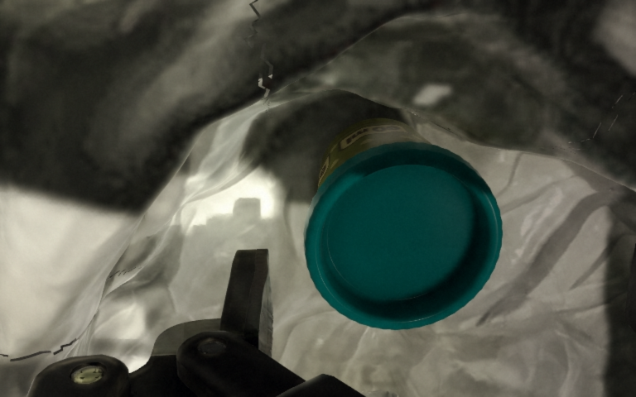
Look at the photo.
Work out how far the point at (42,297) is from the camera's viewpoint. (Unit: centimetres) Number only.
14
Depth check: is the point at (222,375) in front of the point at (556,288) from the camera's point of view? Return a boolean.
true
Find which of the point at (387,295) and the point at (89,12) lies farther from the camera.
point at (387,295)
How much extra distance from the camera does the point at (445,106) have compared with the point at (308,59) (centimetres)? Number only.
6
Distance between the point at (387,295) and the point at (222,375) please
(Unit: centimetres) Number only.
9
